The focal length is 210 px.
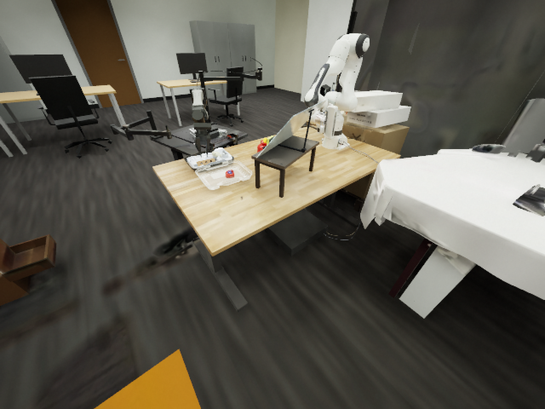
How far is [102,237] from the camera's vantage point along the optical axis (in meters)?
1.861

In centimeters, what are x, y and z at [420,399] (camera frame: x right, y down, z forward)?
(72.9, 96.0, 103.7)

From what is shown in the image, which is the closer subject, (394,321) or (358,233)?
(394,321)

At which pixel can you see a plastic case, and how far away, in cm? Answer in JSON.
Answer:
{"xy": [213, 173], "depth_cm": 131.4}

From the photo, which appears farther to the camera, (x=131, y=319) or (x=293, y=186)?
(x=131, y=319)

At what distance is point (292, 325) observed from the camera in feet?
4.271

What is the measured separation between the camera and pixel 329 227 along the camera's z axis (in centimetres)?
199.4

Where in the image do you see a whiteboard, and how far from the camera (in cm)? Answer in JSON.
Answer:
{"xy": [312, 109], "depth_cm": 100.4}

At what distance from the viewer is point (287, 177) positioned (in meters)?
1.303

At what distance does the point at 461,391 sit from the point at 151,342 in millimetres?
1670

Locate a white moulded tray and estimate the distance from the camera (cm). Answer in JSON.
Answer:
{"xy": [192, 163], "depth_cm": 133.9}

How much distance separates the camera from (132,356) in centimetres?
116.1

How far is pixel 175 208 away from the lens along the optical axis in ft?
7.212

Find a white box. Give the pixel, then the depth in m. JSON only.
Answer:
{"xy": [380, 100], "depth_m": 1.730}

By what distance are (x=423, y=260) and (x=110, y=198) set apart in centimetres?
313.0

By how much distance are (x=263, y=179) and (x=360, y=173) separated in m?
0.630

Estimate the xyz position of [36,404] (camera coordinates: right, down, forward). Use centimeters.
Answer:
(-112.9, 95.4, 100.4)

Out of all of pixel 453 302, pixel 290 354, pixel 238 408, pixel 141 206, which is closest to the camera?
pixel 238 408

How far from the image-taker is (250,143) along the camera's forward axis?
1.736 meters

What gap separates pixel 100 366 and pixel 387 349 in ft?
5.180

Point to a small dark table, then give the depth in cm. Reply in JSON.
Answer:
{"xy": [271, 159], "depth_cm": 105.4}

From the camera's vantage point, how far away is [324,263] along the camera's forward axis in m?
1.669
